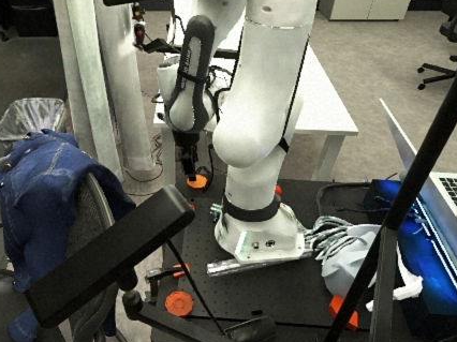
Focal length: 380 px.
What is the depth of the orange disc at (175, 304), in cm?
84.1
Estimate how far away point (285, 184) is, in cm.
118.7
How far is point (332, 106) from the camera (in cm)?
153.3
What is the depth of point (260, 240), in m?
0.884
